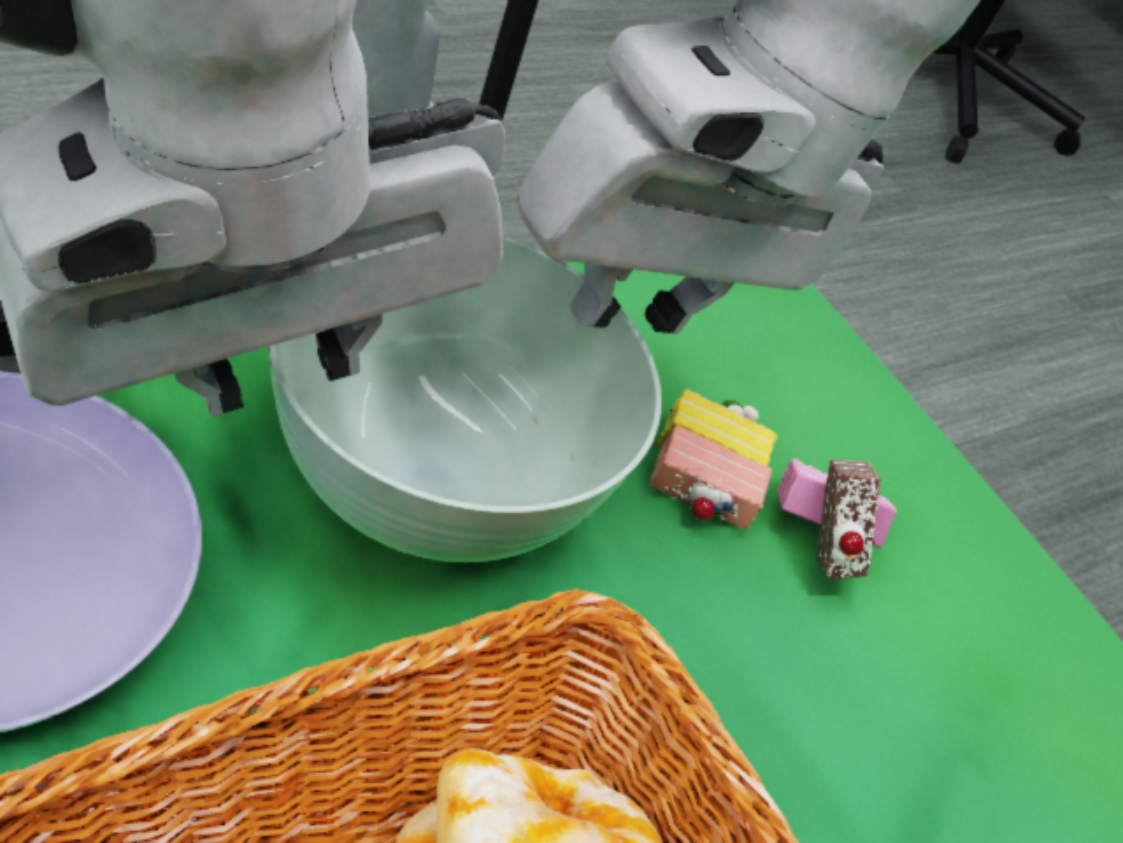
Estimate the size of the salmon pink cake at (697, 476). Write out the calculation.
Real span ≈ 6.6 cm
Edge pixels: (658, 458), (763, 507)
Span in the image = √((763 − 658)² + (507 − 458)²) = 116 px
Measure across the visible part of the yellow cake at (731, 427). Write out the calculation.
Real span ≈ 6.7 cm
Edge pixels: (668, 417), (775, 435)
Span in the image = √((775 − 668)² + (435 − 417)²) = 109 px
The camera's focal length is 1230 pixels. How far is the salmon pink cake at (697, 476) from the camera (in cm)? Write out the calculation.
Depth = focal length × real span / span in the image = 1230 × 6.6 / 116 = 70.0 cm
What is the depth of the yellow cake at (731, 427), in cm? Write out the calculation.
Depth = focal length × real span / span in the image = 1230 × 6.7 / 109 = 75.6 cm
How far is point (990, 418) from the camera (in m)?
2.05
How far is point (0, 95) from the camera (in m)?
1.88
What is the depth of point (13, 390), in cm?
60.9
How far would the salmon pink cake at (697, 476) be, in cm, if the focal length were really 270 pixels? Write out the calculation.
Depth = focal length × real span / span in the image = 270 × 6.6 / 116 = 15.4 cm
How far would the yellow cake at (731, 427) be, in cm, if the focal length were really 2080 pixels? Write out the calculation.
Depth = focal length × real span / span in the image = 2080 × 6.7 / 109 = 127.9 cm
